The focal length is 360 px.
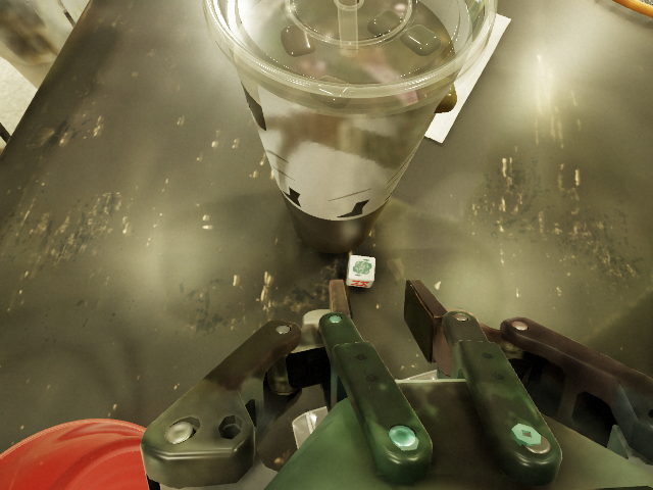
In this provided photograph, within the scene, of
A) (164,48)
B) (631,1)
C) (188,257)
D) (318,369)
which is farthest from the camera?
(631,1)

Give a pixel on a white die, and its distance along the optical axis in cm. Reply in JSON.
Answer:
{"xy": [356, 270], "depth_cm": 22.2}

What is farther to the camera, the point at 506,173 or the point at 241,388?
the point at 506,173

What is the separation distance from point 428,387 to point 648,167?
30.6 centimetres

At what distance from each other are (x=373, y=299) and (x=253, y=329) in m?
0.08

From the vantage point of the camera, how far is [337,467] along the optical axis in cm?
7.2

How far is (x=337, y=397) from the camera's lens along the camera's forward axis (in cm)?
10.3

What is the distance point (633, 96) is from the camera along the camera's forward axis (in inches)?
12.13

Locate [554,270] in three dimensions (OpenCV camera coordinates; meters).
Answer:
(0.156, 0.017, 0.245)

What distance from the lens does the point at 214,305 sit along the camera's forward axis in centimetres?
22.8

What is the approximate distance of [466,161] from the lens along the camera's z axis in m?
0.28

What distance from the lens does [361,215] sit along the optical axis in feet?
0.60

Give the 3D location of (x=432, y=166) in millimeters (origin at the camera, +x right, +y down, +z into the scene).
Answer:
(81, -60, 274)

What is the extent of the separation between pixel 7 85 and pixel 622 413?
3.665 ft

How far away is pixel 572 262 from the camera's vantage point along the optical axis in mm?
248

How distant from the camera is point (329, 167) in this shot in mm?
134

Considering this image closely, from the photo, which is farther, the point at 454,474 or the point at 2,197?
the point at 2,197

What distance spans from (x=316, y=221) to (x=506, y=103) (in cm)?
21.8
